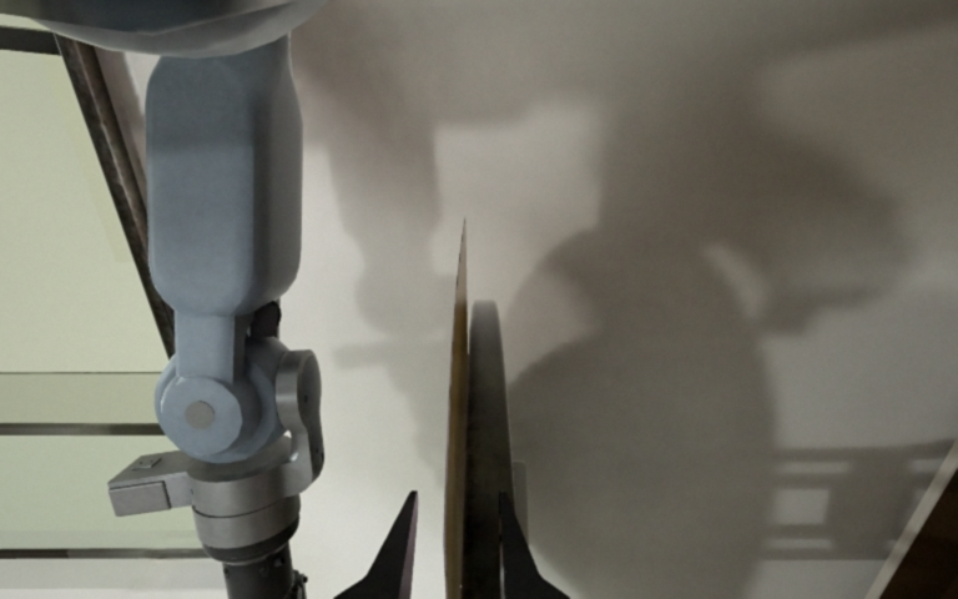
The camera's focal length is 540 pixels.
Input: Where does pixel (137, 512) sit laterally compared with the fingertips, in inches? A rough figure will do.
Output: 9 inches left
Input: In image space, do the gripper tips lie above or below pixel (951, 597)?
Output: Above
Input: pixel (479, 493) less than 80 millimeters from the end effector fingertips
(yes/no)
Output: Yes
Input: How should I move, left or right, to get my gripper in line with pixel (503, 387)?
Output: Right
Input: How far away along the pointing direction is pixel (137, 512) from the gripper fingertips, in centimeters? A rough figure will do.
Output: 18 centimeters
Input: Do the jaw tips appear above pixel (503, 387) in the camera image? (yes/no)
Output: No
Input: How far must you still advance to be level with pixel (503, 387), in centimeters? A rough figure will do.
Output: 8 centimeters
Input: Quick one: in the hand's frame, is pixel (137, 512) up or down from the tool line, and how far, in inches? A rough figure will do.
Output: 8 inches down
